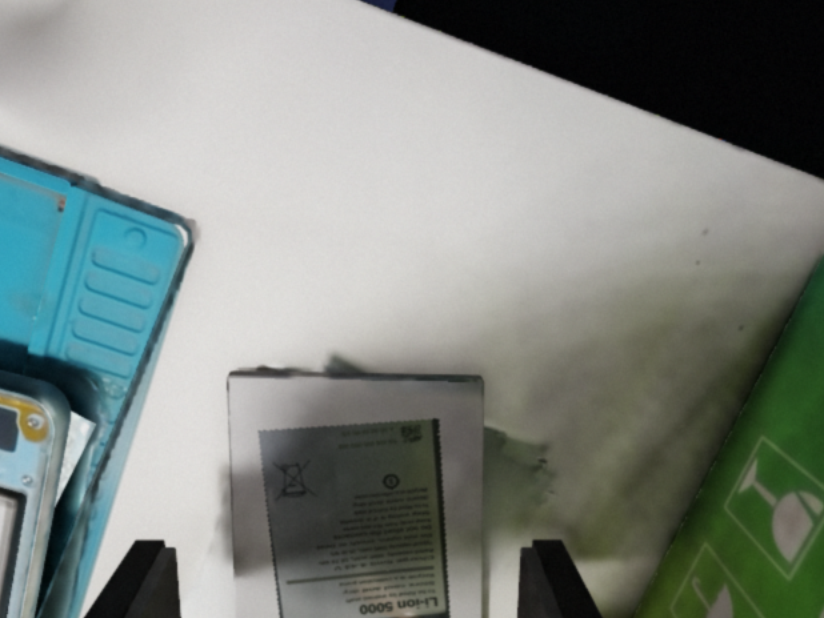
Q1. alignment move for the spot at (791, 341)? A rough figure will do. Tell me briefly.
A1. Translate 11 cm to the right and 5 cm up.

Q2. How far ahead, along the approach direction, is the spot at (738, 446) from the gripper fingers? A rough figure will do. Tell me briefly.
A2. 2 cm from the fingertips.

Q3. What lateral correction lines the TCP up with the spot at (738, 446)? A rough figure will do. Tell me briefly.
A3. Roughly 10 cm to the right.

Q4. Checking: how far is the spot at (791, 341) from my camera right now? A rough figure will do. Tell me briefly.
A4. Looks like 14 cm.

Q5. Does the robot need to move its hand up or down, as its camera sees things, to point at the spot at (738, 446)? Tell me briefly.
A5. Shift up, then it points at the spot at (738, 446).

